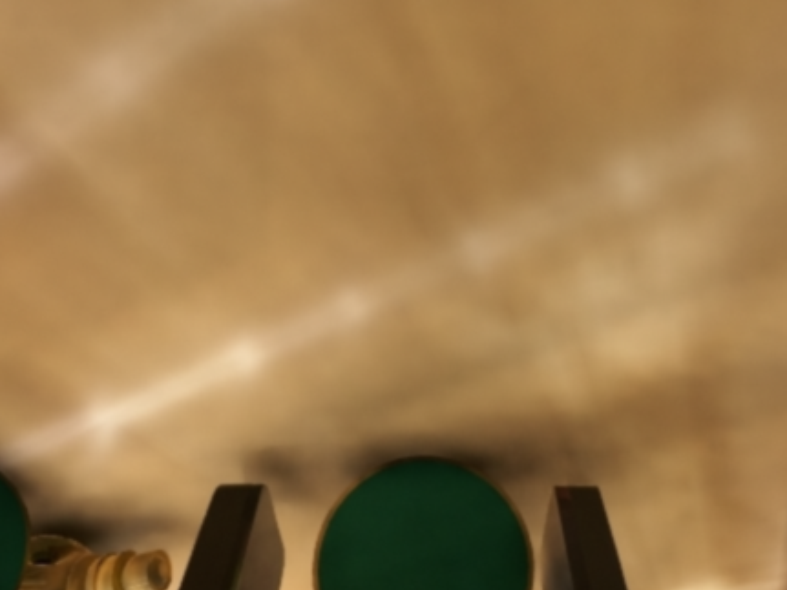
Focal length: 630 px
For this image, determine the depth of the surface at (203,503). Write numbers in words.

Four inches

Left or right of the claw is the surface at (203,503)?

Left

